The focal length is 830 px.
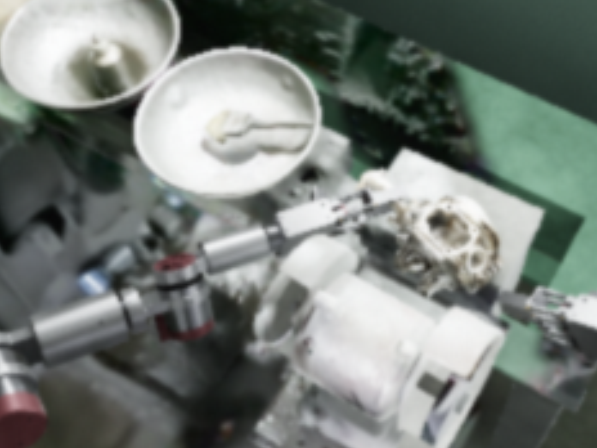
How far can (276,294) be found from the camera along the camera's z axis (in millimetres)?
1093

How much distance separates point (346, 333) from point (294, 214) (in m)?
0.228

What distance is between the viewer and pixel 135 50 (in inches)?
64.98

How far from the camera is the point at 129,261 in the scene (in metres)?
2.484

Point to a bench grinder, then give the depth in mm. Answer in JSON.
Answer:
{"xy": [361, 374], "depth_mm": 1032}

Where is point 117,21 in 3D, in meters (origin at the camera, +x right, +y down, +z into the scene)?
(-0.351, -0.397, 1.675)

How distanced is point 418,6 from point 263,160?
87.1cm

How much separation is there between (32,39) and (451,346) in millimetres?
1061

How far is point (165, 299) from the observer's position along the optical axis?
1.165 metres

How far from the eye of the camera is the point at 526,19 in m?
1.940

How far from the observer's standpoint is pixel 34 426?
1036mm

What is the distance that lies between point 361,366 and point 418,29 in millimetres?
1398

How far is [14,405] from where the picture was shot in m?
1.012

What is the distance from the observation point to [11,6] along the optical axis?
1.602 m

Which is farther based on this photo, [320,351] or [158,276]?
[158,276]

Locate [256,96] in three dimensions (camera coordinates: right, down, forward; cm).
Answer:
(-7.6, -23.7, 155.7)

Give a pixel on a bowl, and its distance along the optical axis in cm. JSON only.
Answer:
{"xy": [127, 6], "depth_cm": 166.1}
